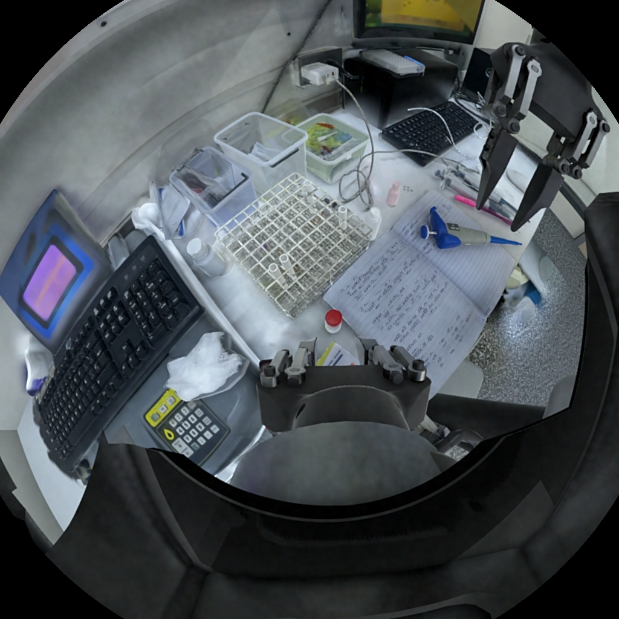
[request] So how far away from us is the black keyboard near (138, 343) in this picture (millimeters)? Digits only.
[reply] 272
[request] So how far away from us is the white gauze near (203, 375) in this picture (millimeters)? Digits only.
[reply] 254
[request] So how far away from us is the cream test tube rack near (318, 236) in this picture (millimeters)? Digits only.
[reply] 403
[request] So how far away from us is the surface at (425, 52) in this picture (millimeters)? Digits only.
[reply] 372
[request] So how far away from us is the surface at (278, 382) in this picture (millimeters)? Digits only.
[reply] 122
[request] So how far away from us is the surface at (199, 384) in this picture (millimeters)? Digits only.
[reply] 255
